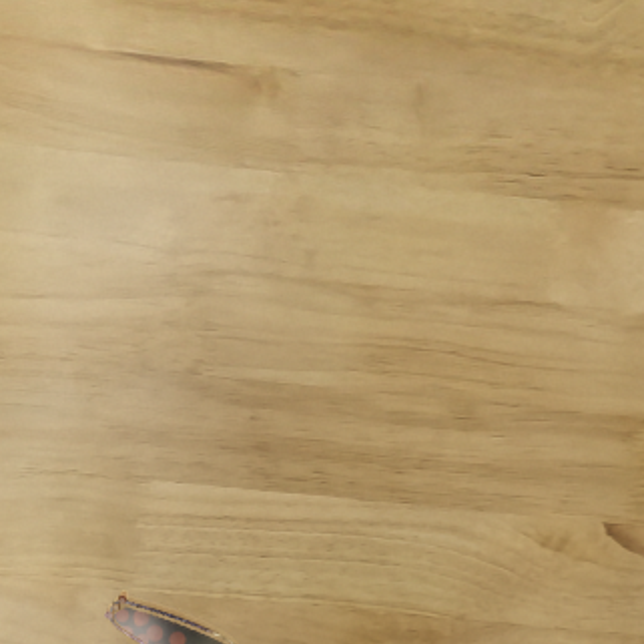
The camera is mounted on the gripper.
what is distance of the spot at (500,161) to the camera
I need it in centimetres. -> It's about 36.1 centimetres away.
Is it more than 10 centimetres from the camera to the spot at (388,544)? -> yes
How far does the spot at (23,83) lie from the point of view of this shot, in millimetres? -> Roughly 300 millimetres from the viewpoint.
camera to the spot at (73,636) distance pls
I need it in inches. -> Roughly 9.1 inches from the viewpoint.
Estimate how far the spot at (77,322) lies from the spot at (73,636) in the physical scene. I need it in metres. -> They're about 0.145 metres apart.
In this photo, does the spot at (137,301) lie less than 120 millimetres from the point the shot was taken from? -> no
